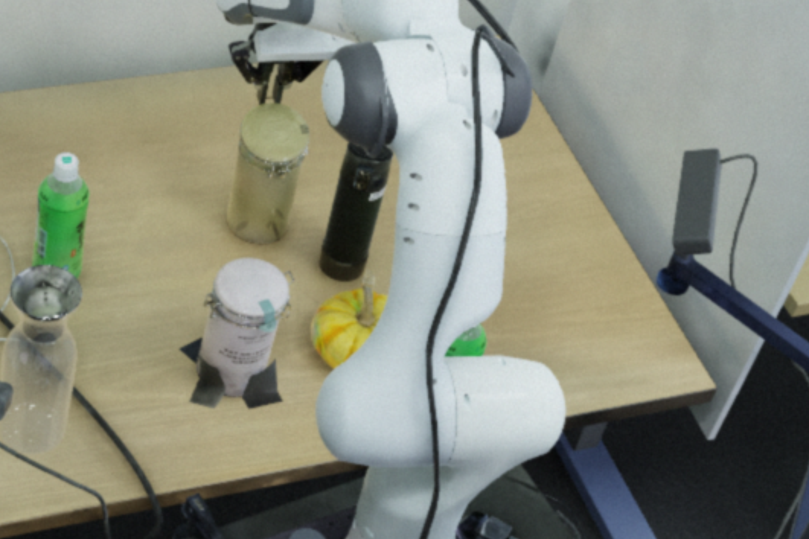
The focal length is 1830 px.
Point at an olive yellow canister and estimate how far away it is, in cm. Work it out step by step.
Position in the image: (278, 124)
Opposite edges: (236, 166), (298, 176)
Span in the image = sqrt((298 - 236)^2 + (176 - 166)^2) = 63 px
Real span: about 8.5 cm
Distance from the camera = focal length * real span / span in the image = 1830 * 8.5 / 63 = 246.9 cm
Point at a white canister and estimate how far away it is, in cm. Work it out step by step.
Position in the image: (233, 318)
Opposite edges: (219, 370), (266, 261)
Span in the image = sqrt((266 - 219)^2 + (370 - 261)^2) = 119 px
Real span: about 15.4 cm
Distance from the camera = focal length * real span / span in the image = 1830 * 15.4 / 119 = 236.8 cm
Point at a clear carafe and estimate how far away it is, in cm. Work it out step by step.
Position in the image: (43, 413)
Opposite edges: (0, 375), (74, 379)
Span in the image = sqrt((74 - 0)^2 + (379 - 375)^2) = 74 px
Real span: about 8.8 cm
Distance from the camera = focal length * real span / span in the image = 1830 * 8.8 / 74 = 217.6 cm
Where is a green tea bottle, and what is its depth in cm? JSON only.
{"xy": [69, 198], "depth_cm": 232.9}
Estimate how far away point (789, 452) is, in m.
3.353
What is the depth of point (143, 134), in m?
2.677
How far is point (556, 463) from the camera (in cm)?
326.0
